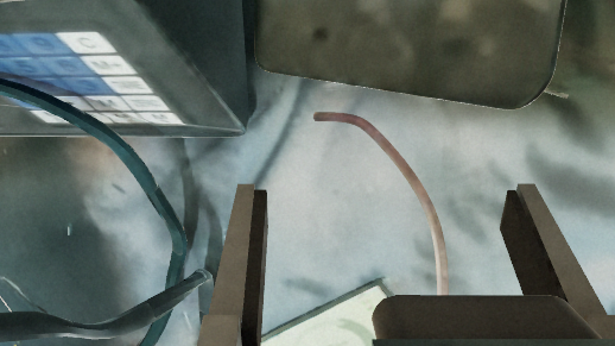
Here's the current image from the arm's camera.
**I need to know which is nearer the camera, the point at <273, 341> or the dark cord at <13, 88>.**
the dark cord at <13, 88>

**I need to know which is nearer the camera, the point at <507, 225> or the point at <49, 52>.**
the point at <507, 225>

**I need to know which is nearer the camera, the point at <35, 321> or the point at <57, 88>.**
the point at <35, 321>

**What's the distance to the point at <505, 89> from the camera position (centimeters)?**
18.6 centimetres

